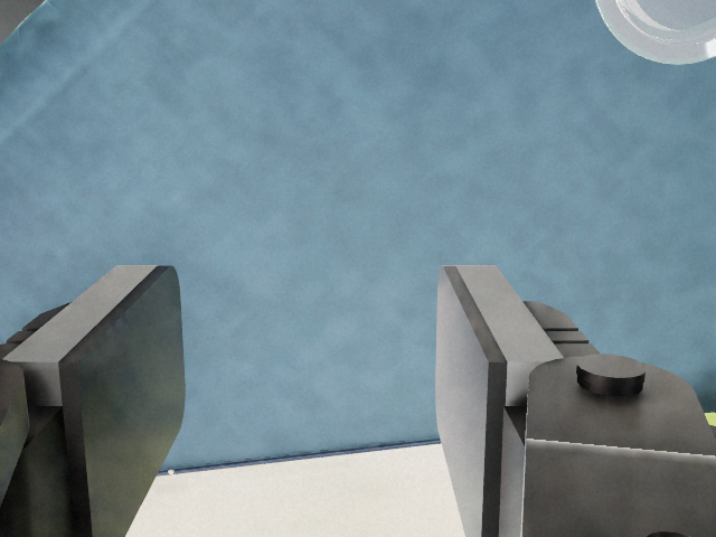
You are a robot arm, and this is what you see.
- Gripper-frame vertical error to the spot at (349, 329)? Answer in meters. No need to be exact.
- Move the gripper 0.06 m down.
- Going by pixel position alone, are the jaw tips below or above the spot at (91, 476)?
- The jaw tips appear above the spot at (91, 476) in the photo.
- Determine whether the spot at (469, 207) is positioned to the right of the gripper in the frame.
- Yes.
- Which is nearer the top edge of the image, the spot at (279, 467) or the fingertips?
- The fingertips are nearer the top of the image than the spot at (279, 467).
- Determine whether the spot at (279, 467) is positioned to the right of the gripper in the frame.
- No.
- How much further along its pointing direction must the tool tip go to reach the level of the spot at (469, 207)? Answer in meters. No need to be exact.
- 0.18 m ahead.
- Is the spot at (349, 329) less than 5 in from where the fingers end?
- No.
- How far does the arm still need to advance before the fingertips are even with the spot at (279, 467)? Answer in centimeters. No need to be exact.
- 18 cm more.
